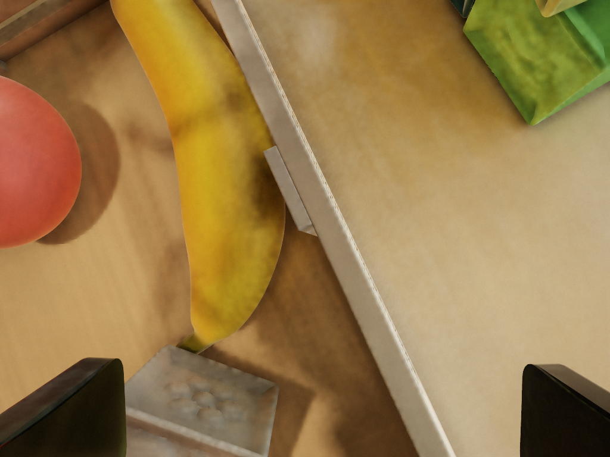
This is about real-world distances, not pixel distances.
direct distance pixel (204, 335)–pixel (323, 318): 5.2 cm
direct distance pixel (403, 147)–pixel (394, 22): 6.0 cm
sensor-to-pixel (394, 22) distance: 18.7 cm
